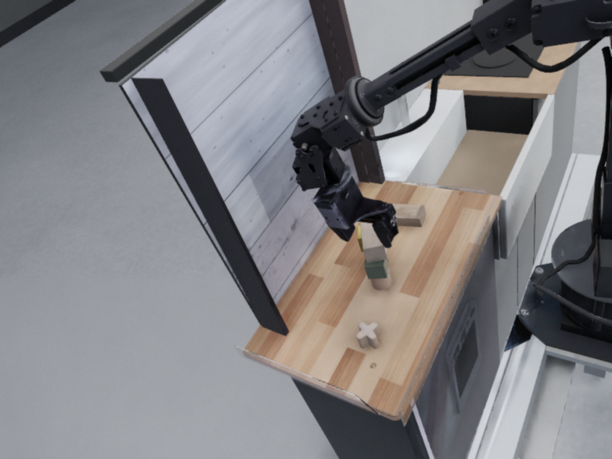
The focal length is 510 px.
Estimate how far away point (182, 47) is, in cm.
52.6
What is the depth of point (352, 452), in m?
0.962
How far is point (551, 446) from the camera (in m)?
0.541
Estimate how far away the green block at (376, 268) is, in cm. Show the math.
True span ≈ 3.3 cm
Endpoints: (364, 268), (388, 268)
Apparent span = 388 − 364 = 24 px
Depth = focal length × true span ÷ apparent span = 510 × 3.3 ÷ 24 = 70.1 cm
